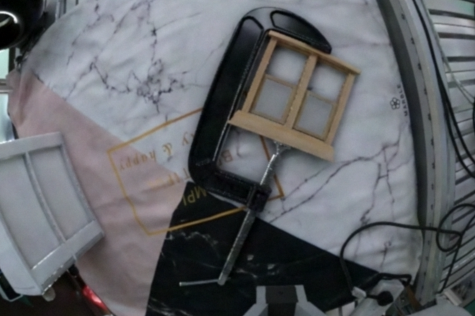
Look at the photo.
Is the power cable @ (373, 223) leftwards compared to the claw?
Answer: no
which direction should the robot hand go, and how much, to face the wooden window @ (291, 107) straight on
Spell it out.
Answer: right thirty-one millimetres; up one hundred twenty-two millimetres
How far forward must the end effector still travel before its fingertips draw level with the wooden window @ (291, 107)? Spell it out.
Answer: two hundred three millimetres
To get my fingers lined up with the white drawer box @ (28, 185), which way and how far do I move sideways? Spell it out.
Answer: left three hundred ninety-five millimetres
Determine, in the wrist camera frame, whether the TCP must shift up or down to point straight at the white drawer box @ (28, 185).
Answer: up
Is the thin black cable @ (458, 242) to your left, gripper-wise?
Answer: no
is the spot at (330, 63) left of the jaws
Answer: no
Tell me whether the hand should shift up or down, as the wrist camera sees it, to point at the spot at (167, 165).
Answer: up
